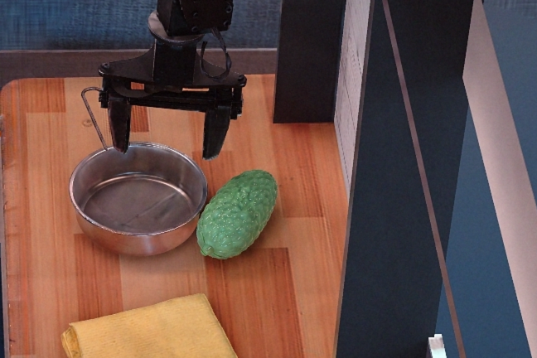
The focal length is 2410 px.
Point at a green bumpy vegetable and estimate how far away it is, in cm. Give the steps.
Position in the image: (237, 219)
Opposite edges: (212, 197), (261, 230)
Apparent size = sqrt((261 - 212)**2 + (230 - 197)**2) = 59 px
Actual size ~ 4.2 cm
Depth = focal length * actual size / apparent size = 2410 * 4.2 / 59 = 171.6 cm
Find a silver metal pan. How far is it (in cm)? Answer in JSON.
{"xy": [137, 195], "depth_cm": 173.0}
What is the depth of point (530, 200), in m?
1.184
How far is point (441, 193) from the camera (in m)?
1.408
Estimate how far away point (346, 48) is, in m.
1.731
